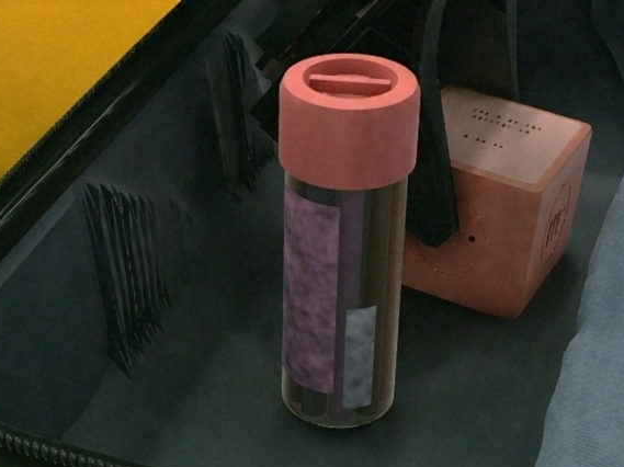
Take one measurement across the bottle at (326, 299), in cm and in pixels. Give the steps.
Actual size ≈ 3.9 cm
Endpoints: (283, 298), (400, 302)
Size in pixels = √((400 - 283)² + (302 - 298)²) = 117 px
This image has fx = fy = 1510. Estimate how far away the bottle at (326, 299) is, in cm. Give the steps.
Depth = focal length · actual size / size in pixels = 1510 · 3.9 / 117 = 50.3 cm
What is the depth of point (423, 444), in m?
0.507
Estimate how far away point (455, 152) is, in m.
0.558
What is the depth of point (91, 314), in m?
0.494
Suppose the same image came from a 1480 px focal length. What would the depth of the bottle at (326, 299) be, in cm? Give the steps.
Depth = focal length · actual size / size in pixels = 1480 · 3.9 / 117 = 49.3 cm
